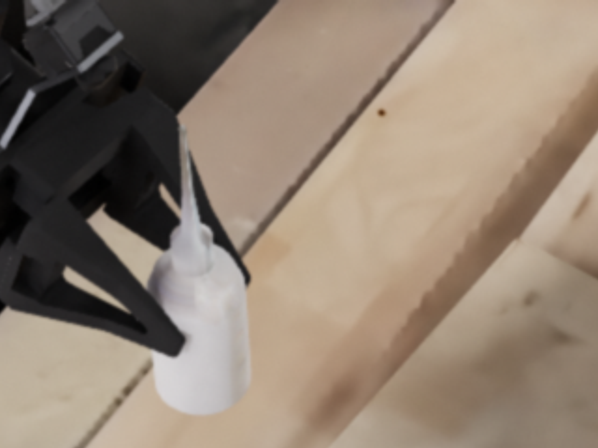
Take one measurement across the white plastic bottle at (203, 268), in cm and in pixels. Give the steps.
True span ≈ 3.4 cm
Edge pixels: (151, 273), (237, 266)
Span in the image = √((237 - 151)² + (273 - 266)²) = 86 px
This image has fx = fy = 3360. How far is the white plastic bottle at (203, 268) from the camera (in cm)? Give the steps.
Distance = focal length · true span / span in the image = 3360 · 3.4 / 86 = 132.8 cm
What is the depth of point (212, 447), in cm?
149.1
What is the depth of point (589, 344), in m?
1.402
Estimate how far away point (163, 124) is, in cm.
135.4
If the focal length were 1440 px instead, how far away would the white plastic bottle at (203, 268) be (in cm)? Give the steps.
Distance = focal length · true span / span in the image = 1440 · 3.4 / 86 = 56.9 cm
